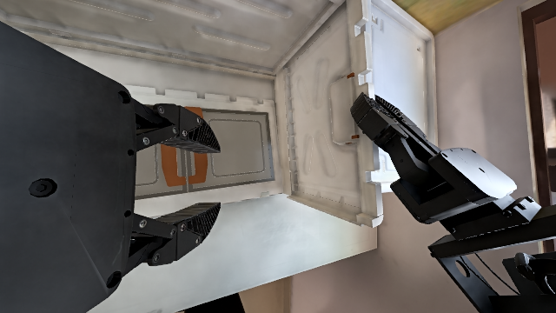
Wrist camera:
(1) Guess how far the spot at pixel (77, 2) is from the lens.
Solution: Around 223 mm.
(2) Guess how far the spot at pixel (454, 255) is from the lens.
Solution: Around 145 mm.
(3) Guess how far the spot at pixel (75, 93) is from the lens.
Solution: Around 52 mm.
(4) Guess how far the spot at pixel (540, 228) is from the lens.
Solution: Around 108 mm.
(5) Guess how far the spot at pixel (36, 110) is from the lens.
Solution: Around 43 mm.
